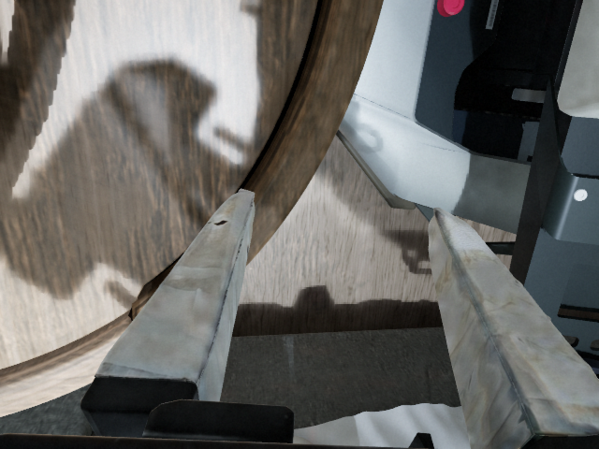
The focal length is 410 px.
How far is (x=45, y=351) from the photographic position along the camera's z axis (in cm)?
16.6

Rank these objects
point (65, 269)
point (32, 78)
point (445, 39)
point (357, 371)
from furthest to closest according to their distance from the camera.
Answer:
1. point (357, 371)
2. point (445, 39)
3. point (65, 269)
4. point (32, 78)

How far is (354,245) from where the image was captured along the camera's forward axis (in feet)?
2.628

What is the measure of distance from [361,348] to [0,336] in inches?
23.67

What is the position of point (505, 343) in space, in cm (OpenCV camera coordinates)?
(3.8, 2.2, 7.7)

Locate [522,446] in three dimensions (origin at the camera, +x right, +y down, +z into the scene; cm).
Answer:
(3.5, 3.5, 6.5)

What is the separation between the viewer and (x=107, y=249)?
0.155m

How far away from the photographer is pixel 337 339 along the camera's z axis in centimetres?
71.5

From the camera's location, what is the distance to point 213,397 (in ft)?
0.258

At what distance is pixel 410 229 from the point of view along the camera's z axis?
80.7 cm

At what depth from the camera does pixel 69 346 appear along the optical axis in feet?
0.542

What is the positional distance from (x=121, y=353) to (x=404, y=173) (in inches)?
18.23

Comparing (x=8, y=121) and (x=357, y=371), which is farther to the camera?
(x=357, y=371)

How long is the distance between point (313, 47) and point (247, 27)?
2.4cm

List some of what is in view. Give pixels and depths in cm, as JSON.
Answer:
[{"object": "brown nightstand", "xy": [300, 128], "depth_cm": 14.0}]

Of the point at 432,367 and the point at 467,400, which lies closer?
the point at 467,400

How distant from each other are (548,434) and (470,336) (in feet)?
0.088

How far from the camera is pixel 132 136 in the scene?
142 millimetres
